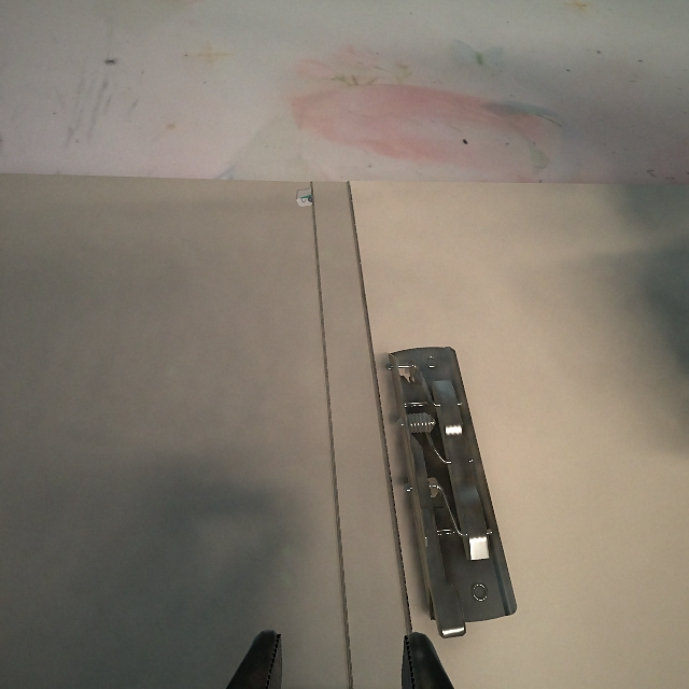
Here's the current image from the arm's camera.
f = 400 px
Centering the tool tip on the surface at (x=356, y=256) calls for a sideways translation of 2 millimetres to the right.
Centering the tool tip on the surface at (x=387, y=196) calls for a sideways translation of 18 millimetres to the right.
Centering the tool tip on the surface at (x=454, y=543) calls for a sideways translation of 38 millimetres to the right.
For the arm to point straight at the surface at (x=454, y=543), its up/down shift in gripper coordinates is 24 millimetres down.
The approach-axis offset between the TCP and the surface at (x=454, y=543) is 56 millimetres.
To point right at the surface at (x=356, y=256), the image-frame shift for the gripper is up.
